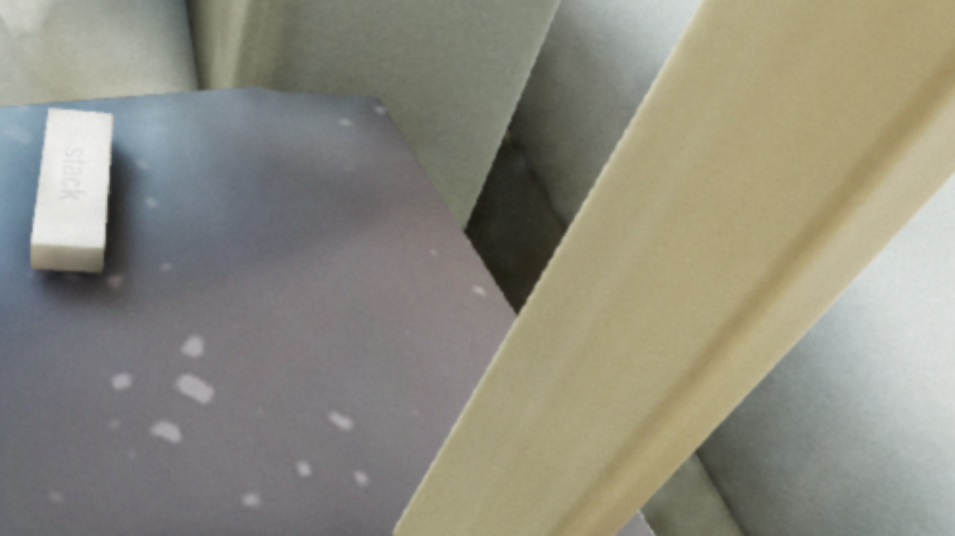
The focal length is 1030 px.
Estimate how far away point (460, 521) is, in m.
0.290
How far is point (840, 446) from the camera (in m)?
0.418
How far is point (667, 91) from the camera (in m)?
0.190
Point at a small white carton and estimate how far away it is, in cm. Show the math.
Pixel: (68, 156)
Edge pixels: (38, 188), (107, 193)
Apparent size = sqrt((107 - 38)^2 + (193 - 188)^2) = 69 px
True size: about 2.5 cm
Distance = focal length * true size / apparent size = 1030 * 2.5 / 69 = 37.3 cm
